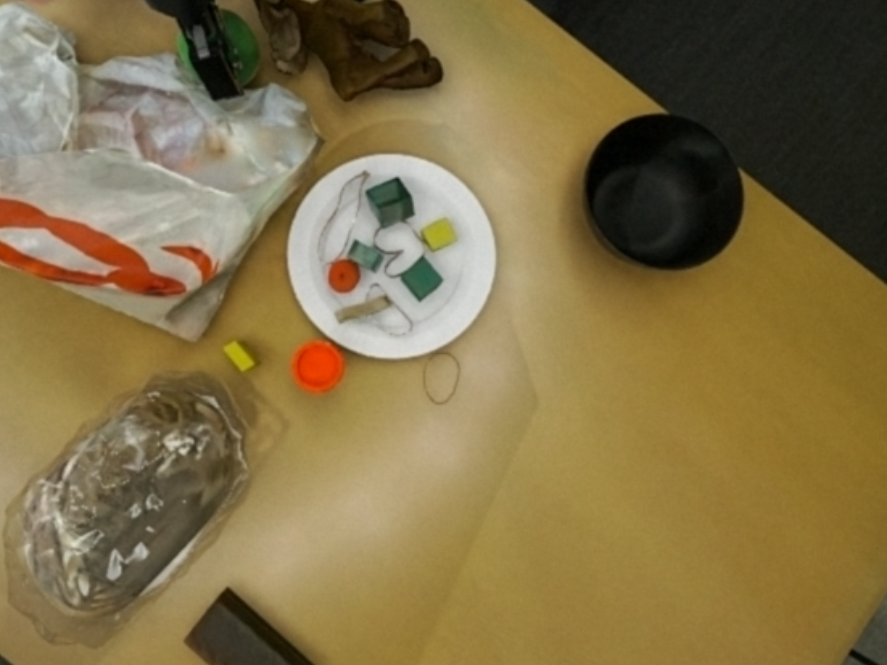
Operator: Would the black bowl at column 646, row 190 make it through a 0.069 m-wide passage? Yes or no?
Robot: no
Operator: whats closer to the camera the black bowl at column 646, row 190 or the dark rectangular block at column 266, row 651
Robot: Going with the dark rectangular block.
